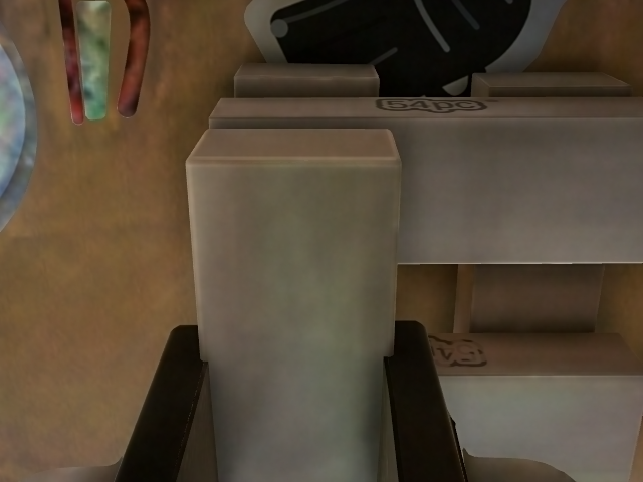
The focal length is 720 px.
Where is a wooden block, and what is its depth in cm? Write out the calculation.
Location: (300, 238)
Opposite edges: (196, 305), (395, 305)
Apparent span = 395 − 196 = 199 px
True span ≈ 2.4 cm
Distance = focal length × true span ÷ apparent span = 720 × 2.4 ÷ 199 = 8.7 cm
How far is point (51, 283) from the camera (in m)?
0.15
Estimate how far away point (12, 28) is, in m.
0.13
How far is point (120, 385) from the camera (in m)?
0.16
